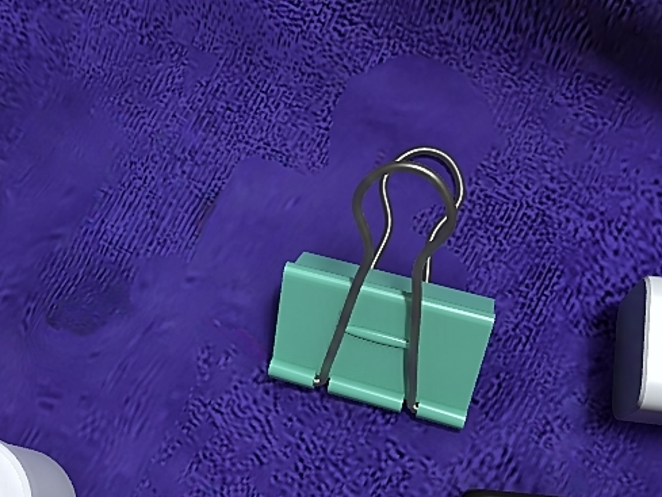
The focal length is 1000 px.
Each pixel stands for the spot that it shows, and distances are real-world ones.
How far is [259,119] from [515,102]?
2.20 inches

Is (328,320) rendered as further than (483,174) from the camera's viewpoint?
No

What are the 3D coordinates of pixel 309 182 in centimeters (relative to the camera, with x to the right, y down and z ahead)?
(-0.5, -1.4, 22.1)

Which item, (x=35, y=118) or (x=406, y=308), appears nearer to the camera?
(x=406, y=308)

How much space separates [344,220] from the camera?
218 mm

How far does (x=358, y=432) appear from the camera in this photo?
0.205 metres

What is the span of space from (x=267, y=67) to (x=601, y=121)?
0.073 m

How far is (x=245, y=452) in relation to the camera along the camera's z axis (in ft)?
0.679

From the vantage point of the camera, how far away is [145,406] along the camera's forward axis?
0.210 meters

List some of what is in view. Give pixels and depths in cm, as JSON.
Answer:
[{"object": "green binder clip", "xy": [372, 335], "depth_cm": 19.5}]

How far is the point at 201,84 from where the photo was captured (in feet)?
0.744

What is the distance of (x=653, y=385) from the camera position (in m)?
0.180

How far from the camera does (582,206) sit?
0.713ft

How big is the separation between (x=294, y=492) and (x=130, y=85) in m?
0.099

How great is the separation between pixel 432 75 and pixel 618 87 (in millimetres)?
39

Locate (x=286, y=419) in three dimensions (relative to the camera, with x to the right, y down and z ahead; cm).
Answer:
(-0.9, 3.6, 20.8)

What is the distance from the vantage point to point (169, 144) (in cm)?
22.2
